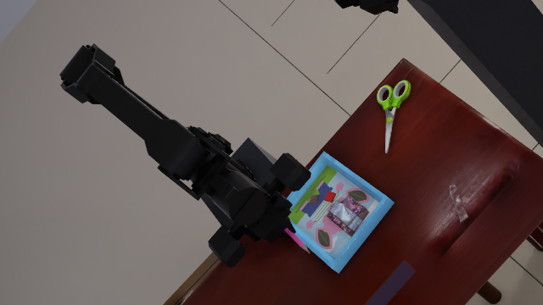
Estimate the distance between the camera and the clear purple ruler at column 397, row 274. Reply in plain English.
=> It's roughly 1.45 meters from the lens.
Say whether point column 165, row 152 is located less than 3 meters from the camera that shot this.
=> Yes.
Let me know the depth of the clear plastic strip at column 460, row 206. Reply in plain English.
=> Roughly 1.44 meters.
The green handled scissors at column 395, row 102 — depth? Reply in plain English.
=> It's about 1.62 meters away.
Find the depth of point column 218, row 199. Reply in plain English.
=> 1.39 meters from the camera.
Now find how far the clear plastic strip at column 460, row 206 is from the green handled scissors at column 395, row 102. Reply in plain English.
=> Roughly 0.25 meters in a straight line.
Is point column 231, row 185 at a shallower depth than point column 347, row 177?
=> Yes.
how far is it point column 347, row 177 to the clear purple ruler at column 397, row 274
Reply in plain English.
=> Around 0.22 meters, point to point.
